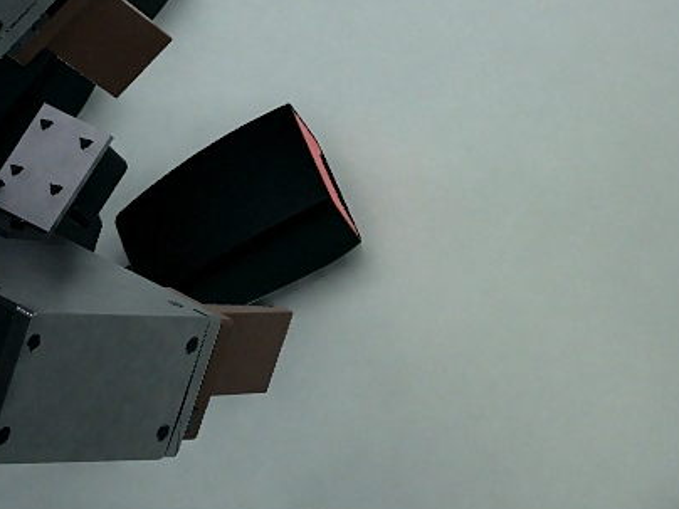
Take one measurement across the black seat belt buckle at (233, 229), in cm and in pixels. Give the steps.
Physical span ≈ 5.4 cm
Edge pixels: (195, 153), (266, 295)
Span in pixels = sqrt((266 - 195)^2 + (295 - 153)^2) = 159 px
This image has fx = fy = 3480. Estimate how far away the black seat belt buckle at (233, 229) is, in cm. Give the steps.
Depth = focal length * physical span / span in pixels = 3480 * 5.4 / 159 = 118.2 cm
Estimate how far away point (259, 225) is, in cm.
114.8
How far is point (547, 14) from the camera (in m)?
1.201
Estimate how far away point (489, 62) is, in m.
1.197
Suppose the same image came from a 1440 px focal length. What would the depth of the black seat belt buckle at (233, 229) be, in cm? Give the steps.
Depth = focal length * physical span / span in pixels = 1440 * 5.4 / 159 = 48.9 cm
